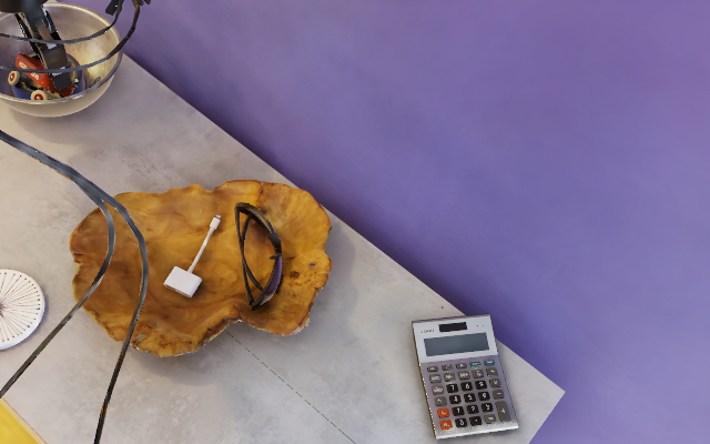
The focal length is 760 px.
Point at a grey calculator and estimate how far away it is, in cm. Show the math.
Location: (468, 406)
Edge pixels: (450, 316), (477, 433)
Size in the image = sqrt((477 - 450)^2 + (433 - 316)^2) = 120 px
Real size: about 14.1 cm
Distance from the camera = focal length * real size / size in the image = 760 * 14.1 / 120 = 89.3 cm
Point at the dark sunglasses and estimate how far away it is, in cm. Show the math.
Location: (264, 299)
Edge pixels: (253, 205), (268, 300)
Size in the image = sqrt((268 - 253)^2 + (300 - 205)^2) = 96 px
Real size: about 11.8 cm
Distance from the camera = focal length * real size / size in the image = 760 * 11.8 / 96 = 93.4 cm
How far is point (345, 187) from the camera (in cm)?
101.6
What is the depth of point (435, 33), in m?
0.751
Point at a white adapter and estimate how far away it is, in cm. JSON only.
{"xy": [182, 286], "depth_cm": 90.6}
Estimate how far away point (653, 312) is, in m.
0.795
